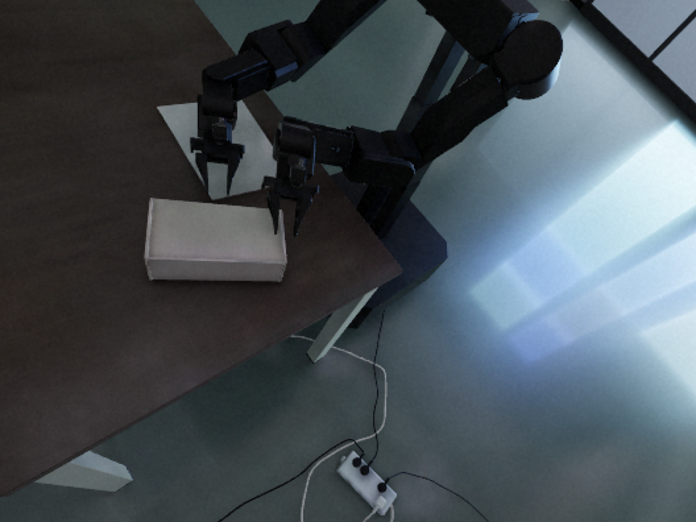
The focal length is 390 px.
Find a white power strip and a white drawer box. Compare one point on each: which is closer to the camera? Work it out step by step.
White power strip: pixel (376, 492), depth ≈ 139.0 cm
White drawer box: pixel (249, 233), depth ≈ 79.0 cm
Compare the depths: 79.0 < 139.0
Closer: white drawer box
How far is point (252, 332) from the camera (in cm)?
76.8
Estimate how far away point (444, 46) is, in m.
1.040
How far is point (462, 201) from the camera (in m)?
2.388
